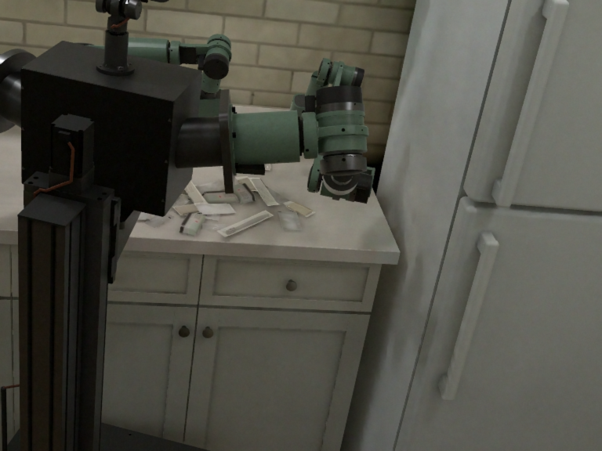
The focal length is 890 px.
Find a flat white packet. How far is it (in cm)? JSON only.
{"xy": [212, 207], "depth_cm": 223.2}
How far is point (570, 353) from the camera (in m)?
2.051
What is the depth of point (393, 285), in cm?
234.9
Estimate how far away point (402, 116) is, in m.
2.382
